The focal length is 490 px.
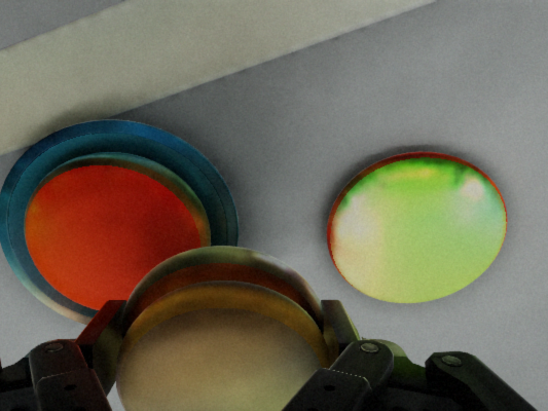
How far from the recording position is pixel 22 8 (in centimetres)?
18.1

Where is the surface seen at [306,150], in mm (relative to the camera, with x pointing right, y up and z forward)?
(13, 23, 203)

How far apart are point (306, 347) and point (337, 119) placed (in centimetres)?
9.6

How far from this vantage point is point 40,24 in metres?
0.18

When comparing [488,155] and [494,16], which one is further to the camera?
[488,155]

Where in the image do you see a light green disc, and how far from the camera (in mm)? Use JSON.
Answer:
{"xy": [433, 202], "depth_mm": 202}

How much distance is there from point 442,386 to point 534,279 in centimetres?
13.8

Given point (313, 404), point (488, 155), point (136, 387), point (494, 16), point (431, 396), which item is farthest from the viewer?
point (488, 155)

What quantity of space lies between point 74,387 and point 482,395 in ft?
0.28

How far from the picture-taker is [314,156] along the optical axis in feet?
0.67

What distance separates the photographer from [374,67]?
190 mm

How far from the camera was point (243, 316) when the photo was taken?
135 mm

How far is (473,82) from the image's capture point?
19.2 centimetres

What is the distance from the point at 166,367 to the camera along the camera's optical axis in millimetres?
139

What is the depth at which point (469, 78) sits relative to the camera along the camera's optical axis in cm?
19.2

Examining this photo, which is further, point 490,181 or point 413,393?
point 490,181

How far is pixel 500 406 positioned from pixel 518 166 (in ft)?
0.43

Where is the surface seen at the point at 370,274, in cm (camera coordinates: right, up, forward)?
(4.2, -3.0, 21.5)
